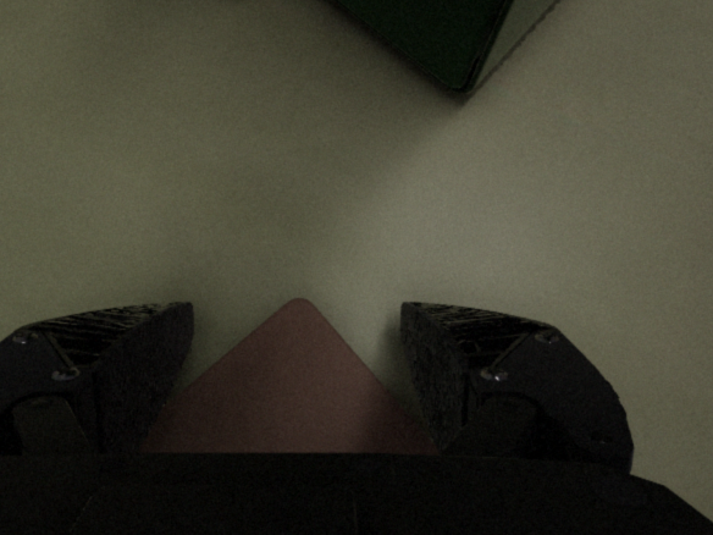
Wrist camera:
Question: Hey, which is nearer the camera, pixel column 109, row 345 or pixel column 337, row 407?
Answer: pixel column 109, row 345

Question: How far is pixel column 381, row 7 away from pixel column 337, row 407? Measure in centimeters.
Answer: 12.9 cm

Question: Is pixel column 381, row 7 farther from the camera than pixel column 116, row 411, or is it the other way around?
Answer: pixel column 381, row 7

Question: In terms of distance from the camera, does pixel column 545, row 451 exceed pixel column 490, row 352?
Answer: nope

